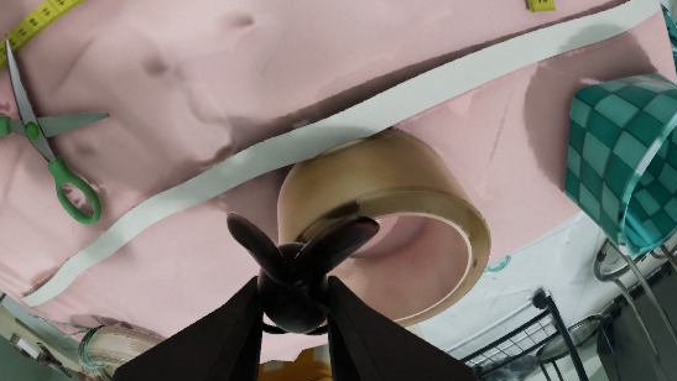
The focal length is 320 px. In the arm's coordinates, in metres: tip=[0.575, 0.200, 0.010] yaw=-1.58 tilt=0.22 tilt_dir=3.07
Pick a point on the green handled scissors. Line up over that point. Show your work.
Green handled scissors: at (45, 129)
Going straight down, the gripper lands at: (295, 278)
Offset right in the image ≈ -0.139 m
Offset up in the image ≈ 0.055 m
Image right, in the arm's axes = (cos(yaw), sin(yaw)) = (cos(-1.58), sin(-1.58)) = (-0.009, -1.000)
Image up, in the arm's axes = (-sin(yaw), cos(yaw)) = (1.000, -0.009)
Move = offset right × image right + offset up × image up = -0.139 × (-0.009, -1.000) + 0.055 × (1.000, -0.009) = (0.056, 0.139) m
New position = tip + move = (0.575, 0.200) + (0.056, 0.139) = (0.631, 0.339) m
Distance to move = √(0.056² + 0.139²) = 0.150 m
Lined up before moving (within 0.02 m)? 0.150 ≥ 0.02, so no
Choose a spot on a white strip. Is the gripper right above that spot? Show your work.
White strip: at (423, 90)
Going straight down, the gripper lands at: (295, 278)
Offset right in the image ≈ 0.053 m
Offset up in the image ≈ 0.065 m
Image right, in the arm's axes = (cos(yaw), sin(yaw)) = (cos(-1.58), sin(-1.58)) = (-0.009, -1.000)
Image up, in the arm's axes = (-sin(yaw), cos(yaw)) = (1.000, -0.009)
Move = offset right × image right + offset up × image up = 0.053 × (-0.009, -1.000) + 0.065 × (1.000, -0.009) = (0.065, -0.054) m
New position = tip + move = (0.575, 0.200) + (0.065, -0.054) = (0.640, 0.146) m
Distance to move = √(0.065² + (-0.054)²) = 0.085 m
Lined up (within 0.02 m)? 0.085 ≥ 0.02, so no
